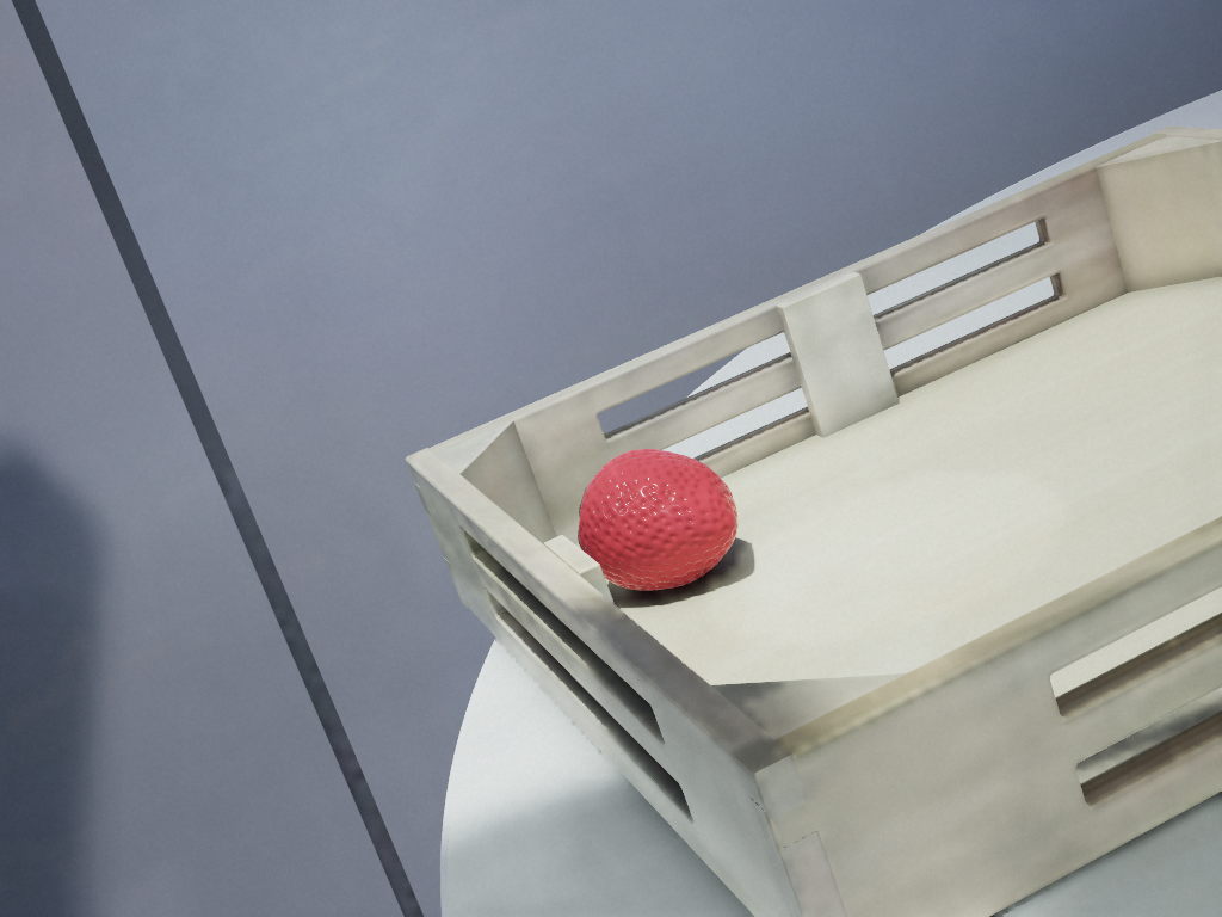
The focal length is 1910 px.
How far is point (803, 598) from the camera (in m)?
0.53
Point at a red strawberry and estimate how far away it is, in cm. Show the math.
Location: (671, 523)
Edge pixels: (579, 519), (737, 519)
Size in the image = 737 − 579 = 158 px
Real size ≈ 4.6 cm
Depth = focal length × real size ÷ size in the image = 1910 × 4.6 ÷ 158 = 55.6 cm
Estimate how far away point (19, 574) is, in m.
1.25
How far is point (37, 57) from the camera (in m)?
1.18
